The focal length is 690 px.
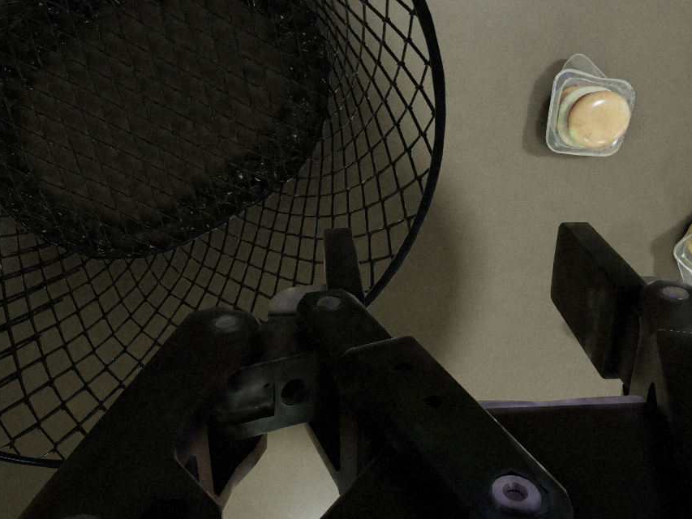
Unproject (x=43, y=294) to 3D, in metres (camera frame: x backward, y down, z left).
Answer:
(-0.315, 0.016, 0.138)

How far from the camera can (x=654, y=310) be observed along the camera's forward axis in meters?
0.123

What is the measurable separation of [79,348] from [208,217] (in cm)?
9.1

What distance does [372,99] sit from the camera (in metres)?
0.293

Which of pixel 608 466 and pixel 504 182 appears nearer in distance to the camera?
pixel 608 466

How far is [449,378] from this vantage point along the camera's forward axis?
9.7 centimetres

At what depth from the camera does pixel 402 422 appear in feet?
0.292

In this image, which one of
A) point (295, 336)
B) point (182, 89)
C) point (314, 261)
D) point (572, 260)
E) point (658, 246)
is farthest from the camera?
point (658, 246)

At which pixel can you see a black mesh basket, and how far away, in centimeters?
[436,71], 18.2 centimeters

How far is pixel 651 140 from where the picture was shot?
0.313 metres

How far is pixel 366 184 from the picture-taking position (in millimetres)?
308

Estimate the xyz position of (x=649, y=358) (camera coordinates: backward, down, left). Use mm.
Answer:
(-112, 16, -49)

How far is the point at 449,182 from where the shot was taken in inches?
12.28

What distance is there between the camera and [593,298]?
149 mm

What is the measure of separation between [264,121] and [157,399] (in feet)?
0.683

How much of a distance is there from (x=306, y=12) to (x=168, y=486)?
22.8 centimetres

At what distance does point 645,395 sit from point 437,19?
0.209 metres

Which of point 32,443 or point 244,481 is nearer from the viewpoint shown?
point 32,443

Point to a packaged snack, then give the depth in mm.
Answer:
(599, 126), 277 mm
